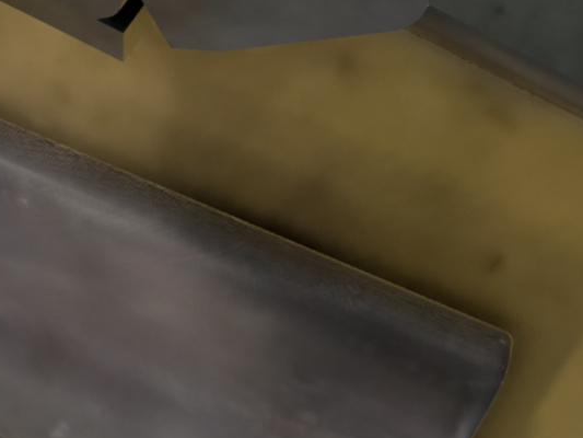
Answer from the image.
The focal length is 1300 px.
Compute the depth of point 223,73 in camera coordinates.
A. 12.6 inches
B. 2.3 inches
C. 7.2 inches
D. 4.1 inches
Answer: A. 12.6 inches
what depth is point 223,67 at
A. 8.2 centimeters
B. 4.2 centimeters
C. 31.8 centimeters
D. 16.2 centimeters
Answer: C. 31.8 centimeters
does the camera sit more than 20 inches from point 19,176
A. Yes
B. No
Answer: B. No
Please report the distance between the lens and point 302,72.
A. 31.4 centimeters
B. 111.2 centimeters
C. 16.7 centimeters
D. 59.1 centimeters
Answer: A. 31.4 centimeters
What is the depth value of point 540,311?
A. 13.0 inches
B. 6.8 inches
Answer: A. 13.0 inches
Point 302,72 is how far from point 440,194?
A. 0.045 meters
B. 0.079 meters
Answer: A. 0.045 meters
